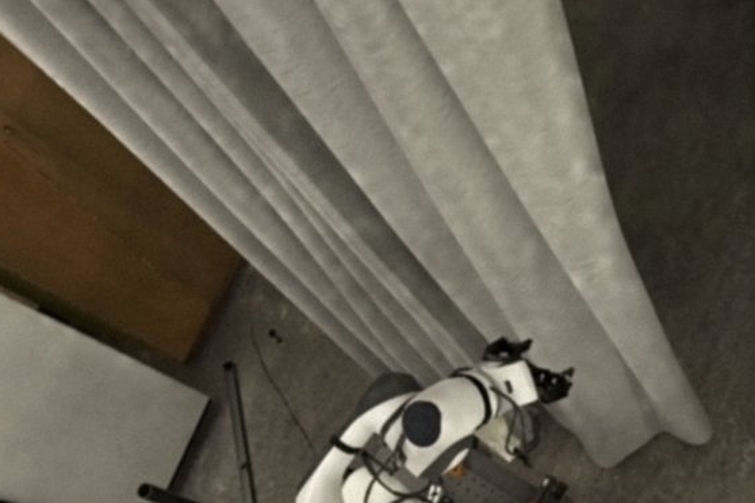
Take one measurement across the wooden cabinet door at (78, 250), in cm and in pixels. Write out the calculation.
Real size ≈ 24.3 cm
Edge pixels: (45, 290), (101, 224)
Apparent size = √((101 − 45)² + (290 − 224)²) = 87 px
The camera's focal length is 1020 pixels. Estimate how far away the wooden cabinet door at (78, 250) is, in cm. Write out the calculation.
Depth = focal length × real size ÷ apparent size = 1020 × 24.3 ÷ 87 = 284.9 cm
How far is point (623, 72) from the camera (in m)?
3.441
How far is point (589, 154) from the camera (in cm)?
139.5
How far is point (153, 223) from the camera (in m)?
3.084
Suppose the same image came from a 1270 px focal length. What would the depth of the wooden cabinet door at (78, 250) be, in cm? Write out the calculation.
Depth = focal length × real size ÷ apparent size = 1270 × 24.3 ÷ 87 = 354.7 cm
